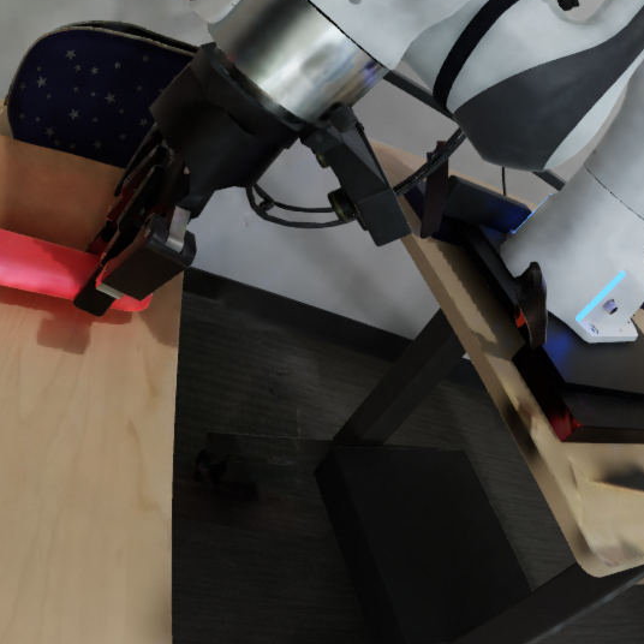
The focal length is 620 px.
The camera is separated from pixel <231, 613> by 42 inches.
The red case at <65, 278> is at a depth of 14 inches.
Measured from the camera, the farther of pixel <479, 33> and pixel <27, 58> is pixel <27, 58>.
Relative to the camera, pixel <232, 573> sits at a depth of 45 inches.
